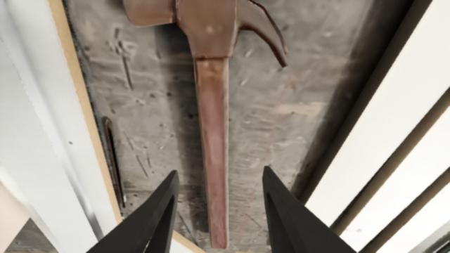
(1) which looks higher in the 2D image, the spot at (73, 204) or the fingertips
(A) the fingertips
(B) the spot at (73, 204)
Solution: A
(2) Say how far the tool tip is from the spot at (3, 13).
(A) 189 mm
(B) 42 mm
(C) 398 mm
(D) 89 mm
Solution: A
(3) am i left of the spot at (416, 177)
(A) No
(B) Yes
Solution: B
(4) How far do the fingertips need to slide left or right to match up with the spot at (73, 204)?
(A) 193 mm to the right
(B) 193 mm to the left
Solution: B
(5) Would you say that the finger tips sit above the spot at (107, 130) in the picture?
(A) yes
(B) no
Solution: B
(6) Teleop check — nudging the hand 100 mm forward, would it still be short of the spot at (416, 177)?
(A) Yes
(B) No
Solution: B
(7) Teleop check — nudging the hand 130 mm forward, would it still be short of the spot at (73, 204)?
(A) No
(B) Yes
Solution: A
